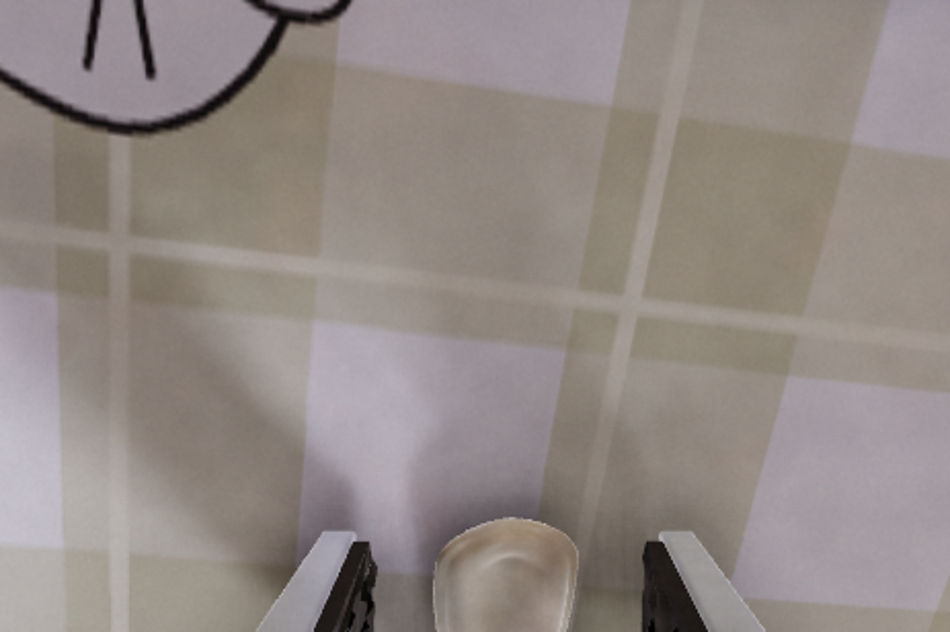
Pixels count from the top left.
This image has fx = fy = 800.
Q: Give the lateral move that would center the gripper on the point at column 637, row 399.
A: Right 0.7 inches
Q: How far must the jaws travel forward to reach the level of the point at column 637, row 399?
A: 0.3 inches
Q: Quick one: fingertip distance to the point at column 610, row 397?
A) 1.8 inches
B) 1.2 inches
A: B)
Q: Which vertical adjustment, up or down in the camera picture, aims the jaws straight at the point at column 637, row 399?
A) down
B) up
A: B)
